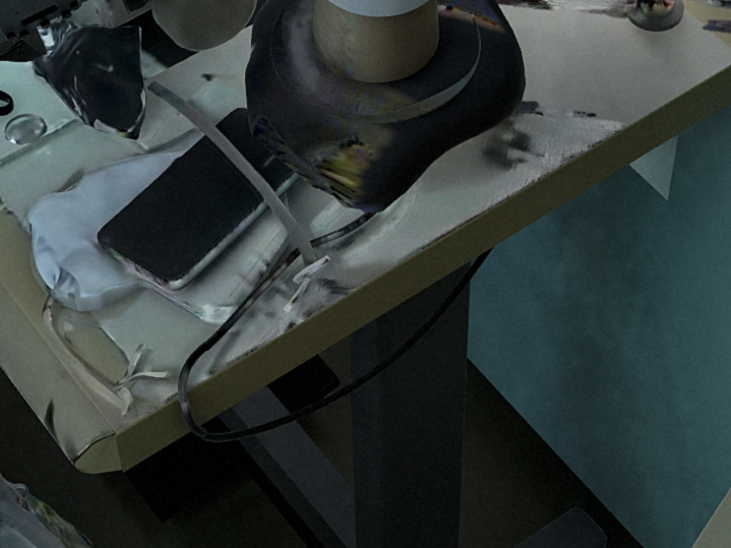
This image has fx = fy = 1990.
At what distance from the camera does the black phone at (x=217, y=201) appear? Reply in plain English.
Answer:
It's about 46.8 in away.
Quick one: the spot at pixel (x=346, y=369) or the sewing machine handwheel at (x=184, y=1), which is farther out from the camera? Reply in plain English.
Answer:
The farther one is the spot at pixel (x=346, y=369).
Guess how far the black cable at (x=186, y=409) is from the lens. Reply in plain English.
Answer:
Estimated at 44.3 in.
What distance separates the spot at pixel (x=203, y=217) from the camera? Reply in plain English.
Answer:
46.5 in or so.
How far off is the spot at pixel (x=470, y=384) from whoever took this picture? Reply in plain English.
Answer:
Maybe 79.4 in.
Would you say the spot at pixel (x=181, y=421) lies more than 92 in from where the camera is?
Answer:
Nope.
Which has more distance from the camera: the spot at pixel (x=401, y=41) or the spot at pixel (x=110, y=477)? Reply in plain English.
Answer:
The farther one is the spot at pixel (x=110, y=477).
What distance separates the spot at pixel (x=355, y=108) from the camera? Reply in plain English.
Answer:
Roughly 42.0 in.
